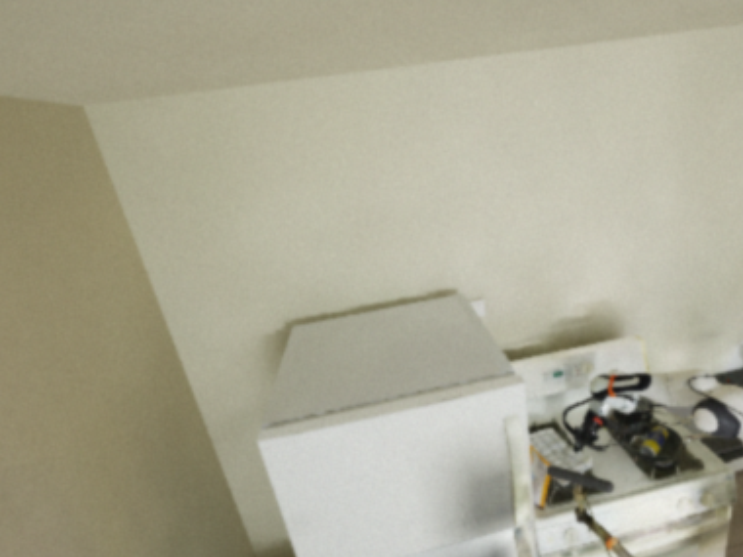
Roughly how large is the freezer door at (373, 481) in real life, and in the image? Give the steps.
Actual size: about 70.0 cm
Opposite edges: (277, 504), (529, 446)
Size in the image = sqrt((529 - 277)^2 + (504 - 446)^2) = 259 px
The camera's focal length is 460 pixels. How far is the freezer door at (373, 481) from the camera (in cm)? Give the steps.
Distance = focal length * actual size / size in the image = 460 * 70.0 / 259 = 124.3 cm
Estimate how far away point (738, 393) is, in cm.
128.4
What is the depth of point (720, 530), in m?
1.704
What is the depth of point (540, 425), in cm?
202.3
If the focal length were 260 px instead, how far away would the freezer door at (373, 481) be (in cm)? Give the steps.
Distance = focal length * actual size / size in the image = 260 * 70.0 / 259 = 70.3 cm
